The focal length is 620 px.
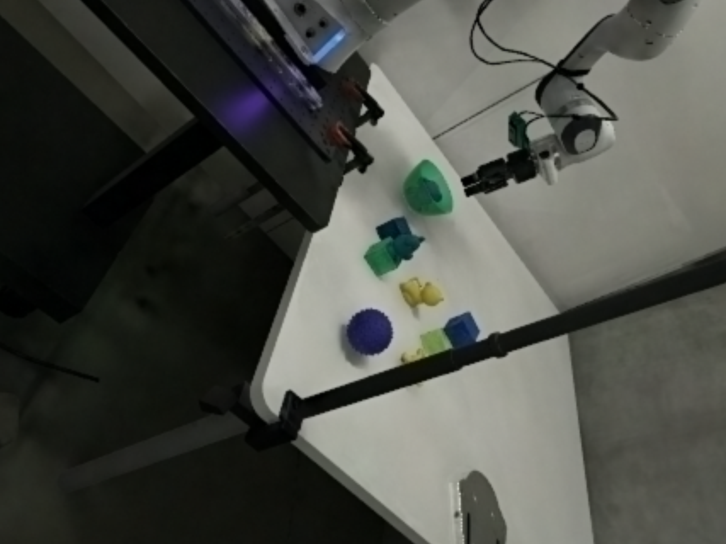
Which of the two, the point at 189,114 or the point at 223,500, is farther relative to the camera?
the point at 189,114

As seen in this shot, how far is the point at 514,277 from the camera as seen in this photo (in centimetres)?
205.7

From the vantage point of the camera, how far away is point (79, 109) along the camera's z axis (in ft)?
5.026

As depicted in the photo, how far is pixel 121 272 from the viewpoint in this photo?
1.705 metres

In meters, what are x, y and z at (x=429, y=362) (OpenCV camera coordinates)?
(0.087, 0.119, 0.817)

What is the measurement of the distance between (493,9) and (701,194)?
0.874 m

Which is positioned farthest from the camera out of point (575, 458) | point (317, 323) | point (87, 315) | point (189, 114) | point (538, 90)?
point (189, 114)

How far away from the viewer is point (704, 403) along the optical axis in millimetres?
1804

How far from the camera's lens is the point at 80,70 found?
1.856 m

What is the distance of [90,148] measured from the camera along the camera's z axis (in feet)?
4.977

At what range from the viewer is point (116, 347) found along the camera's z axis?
1.605 meters

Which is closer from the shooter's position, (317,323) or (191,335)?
(317,323)

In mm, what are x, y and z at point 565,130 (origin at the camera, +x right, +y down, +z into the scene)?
(426, -300, 1305)

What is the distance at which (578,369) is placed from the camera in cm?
216.2

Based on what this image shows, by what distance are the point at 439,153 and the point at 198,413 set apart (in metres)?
1.060

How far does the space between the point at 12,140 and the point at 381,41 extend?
0.993 meters

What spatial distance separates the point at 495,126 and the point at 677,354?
2.994 ft
